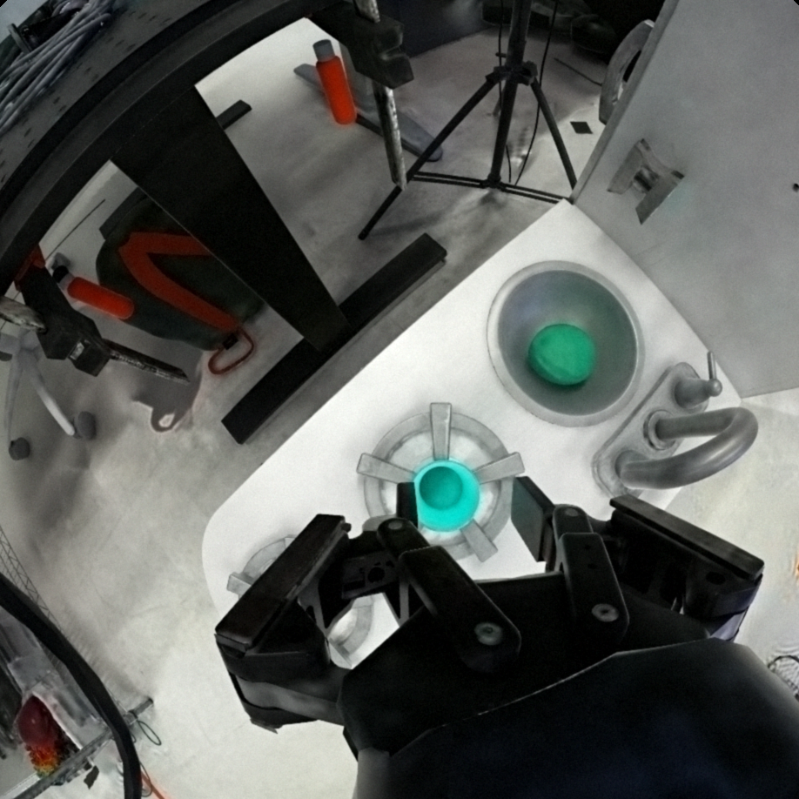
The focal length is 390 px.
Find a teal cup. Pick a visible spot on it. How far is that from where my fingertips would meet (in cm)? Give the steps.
Where the fingertips would meet: at (462, 498), depth ≈ 16.9 cm
Teal cup: at (450, 509), depth ≈ 31.6 cm
Forward = object depth − fingertip depth = 31.6 − 16.9 = 14.7 cm
Right of the fingertips ≈ 1.4 cm
Down from the fingertips ≈ 4.0 cm
Total distance = √(forward² + right² + down²) = √(14.7² + 1.4² + 4.0²) = 15.3 cm
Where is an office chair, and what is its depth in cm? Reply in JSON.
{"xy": [26, 356], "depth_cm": 72.2}
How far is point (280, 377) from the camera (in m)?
0.788
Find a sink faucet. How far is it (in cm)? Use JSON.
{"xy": [735, 442], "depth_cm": 16.8}
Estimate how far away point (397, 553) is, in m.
0.104
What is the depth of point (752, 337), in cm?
26.3
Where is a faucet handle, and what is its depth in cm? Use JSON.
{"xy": [694, 395], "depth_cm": 29.1}
